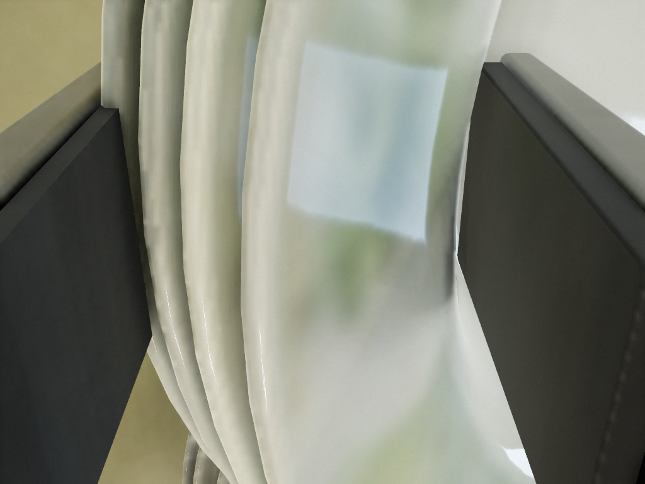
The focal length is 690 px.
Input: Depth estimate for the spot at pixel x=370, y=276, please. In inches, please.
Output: 2.6in
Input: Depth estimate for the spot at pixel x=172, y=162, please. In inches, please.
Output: 2.6in
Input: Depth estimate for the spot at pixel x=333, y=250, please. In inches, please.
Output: 2.4in
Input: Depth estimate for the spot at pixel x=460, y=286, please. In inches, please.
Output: 4.6in
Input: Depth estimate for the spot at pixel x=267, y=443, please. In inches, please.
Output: 2.5in
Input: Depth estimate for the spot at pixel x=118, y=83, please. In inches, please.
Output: 2.7in
